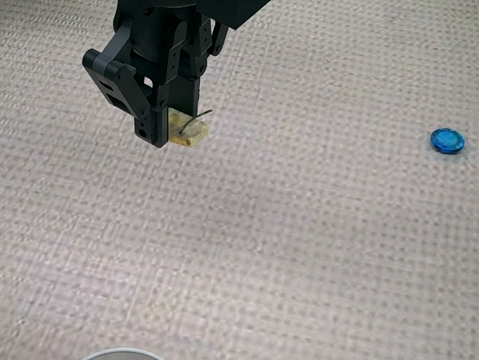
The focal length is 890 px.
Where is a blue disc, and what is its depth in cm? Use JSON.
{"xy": [441, 140], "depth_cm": 77.2}
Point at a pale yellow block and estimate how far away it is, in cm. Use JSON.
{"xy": [193, 130], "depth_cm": 60.2}
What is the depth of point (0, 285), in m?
0.632
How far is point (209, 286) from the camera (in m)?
0.644
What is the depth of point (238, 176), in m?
0.732
